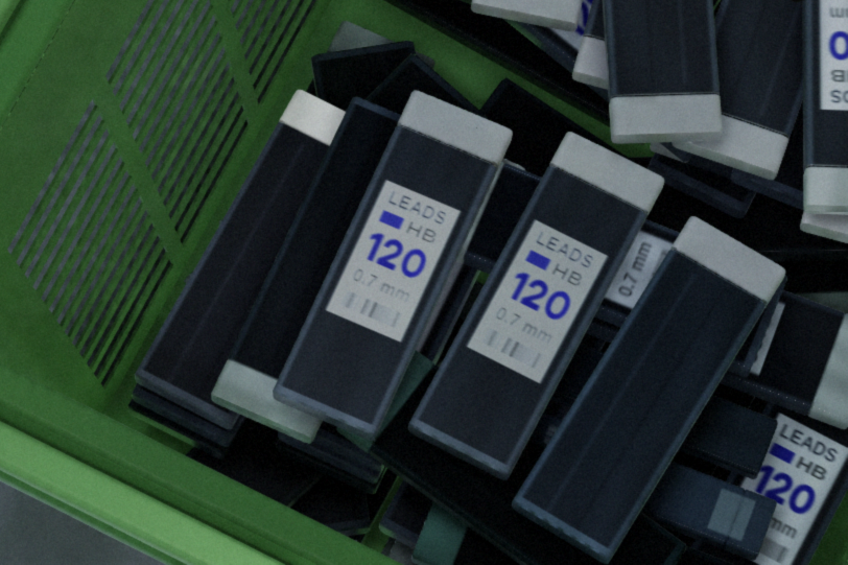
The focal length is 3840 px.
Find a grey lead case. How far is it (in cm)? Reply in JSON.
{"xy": [376, 290], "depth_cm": 110.3}
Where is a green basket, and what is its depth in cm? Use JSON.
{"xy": [29, 95], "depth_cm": 97.9}
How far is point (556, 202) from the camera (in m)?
1.112
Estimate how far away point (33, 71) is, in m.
0.975
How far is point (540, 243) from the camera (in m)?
1.108
